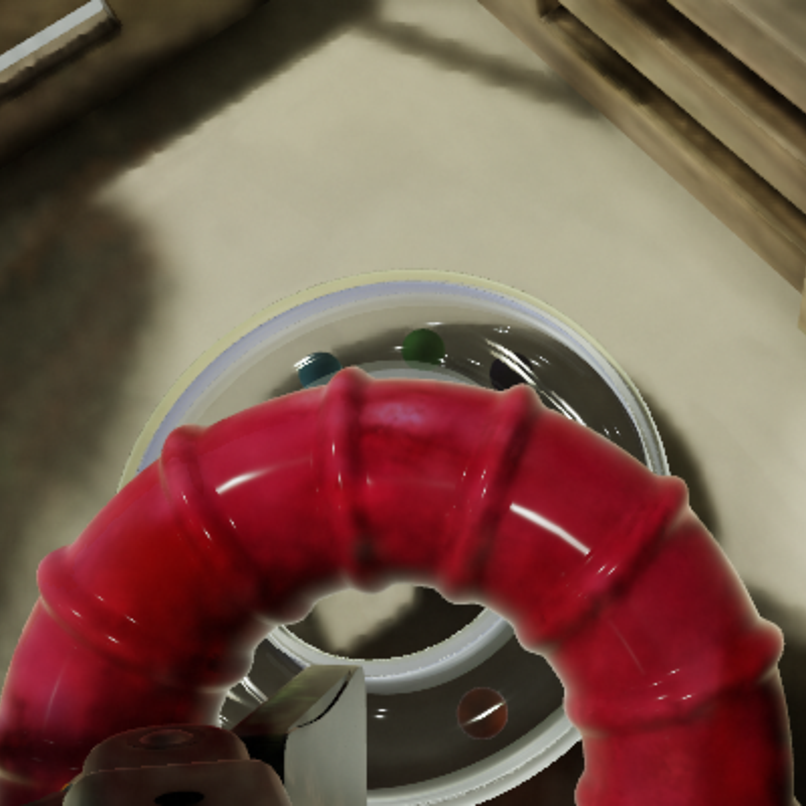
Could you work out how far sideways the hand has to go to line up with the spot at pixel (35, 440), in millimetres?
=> 93 millimetres left
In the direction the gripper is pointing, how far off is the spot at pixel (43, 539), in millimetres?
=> 48 millimetres
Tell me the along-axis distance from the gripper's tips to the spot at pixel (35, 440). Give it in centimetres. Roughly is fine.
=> 6 centimetres
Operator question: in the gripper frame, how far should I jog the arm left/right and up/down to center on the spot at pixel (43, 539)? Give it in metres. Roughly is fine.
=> 0.09 metres left / 0.02 metres up
